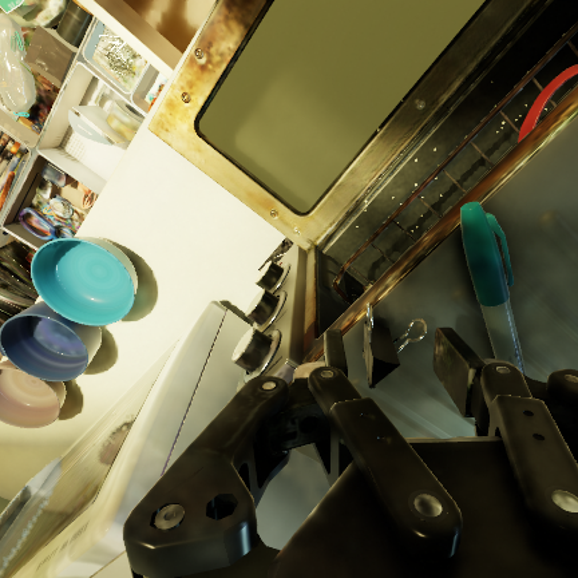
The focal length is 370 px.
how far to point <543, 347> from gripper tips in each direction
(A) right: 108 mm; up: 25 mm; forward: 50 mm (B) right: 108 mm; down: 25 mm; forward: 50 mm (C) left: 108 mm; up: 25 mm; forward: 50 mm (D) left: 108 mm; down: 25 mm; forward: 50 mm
B
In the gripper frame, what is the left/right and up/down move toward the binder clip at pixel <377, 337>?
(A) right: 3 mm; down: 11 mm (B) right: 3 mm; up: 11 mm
A
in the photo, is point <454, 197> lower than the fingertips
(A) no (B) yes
A
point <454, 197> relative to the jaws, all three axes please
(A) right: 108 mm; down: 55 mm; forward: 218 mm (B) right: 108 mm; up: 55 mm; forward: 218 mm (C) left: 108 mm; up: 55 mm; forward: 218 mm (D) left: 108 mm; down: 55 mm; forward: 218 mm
B
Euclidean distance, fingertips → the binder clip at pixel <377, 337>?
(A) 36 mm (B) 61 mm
A
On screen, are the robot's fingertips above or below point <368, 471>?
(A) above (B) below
A
